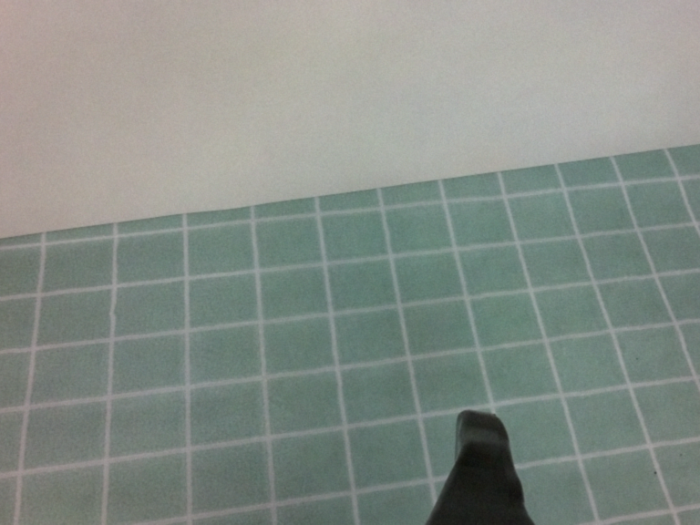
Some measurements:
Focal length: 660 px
From where this photo was taken, how far away is the spot at pixel column 26, row 469?
1) 18.5 cm
2) 40.1 cm
2
Looking at this photo, would you say the spot at pixel column 7, row 117 is nearer to the camera than the spot at pixel column 69, row 271?
1) No
2) Yes
2
The spot at pixel column 94, row 140 — depth?
1) 20.2 cm
2) 40.4 cm
2
Depth estimate for the spot at pixel column 306, row 216, please.
1) 48.5 cm
2) 30.1 cm
3) 18.7 cm
1
Tell me how far into the scene the spot at pixel column 371, row 125 sits, measured from the camera.
1) 43.3 cm
2) 87.2 cm
1
depth of the spot at pixel column 241, row 166
1) 44.8 cm
2) 83.4 cm
1
Roughly how far is the spot at pixel column 26, row 469 from the spot at pixel column 94, row 140 in the actual scene?
1) 33.7 cm
2) 19.9 cm
2
Estimate the true distance between the spot at pixel column 69, row 271 and the spot at pixel column 306, row 216.
1) 23.6 cm
2) 16.6 cm
2
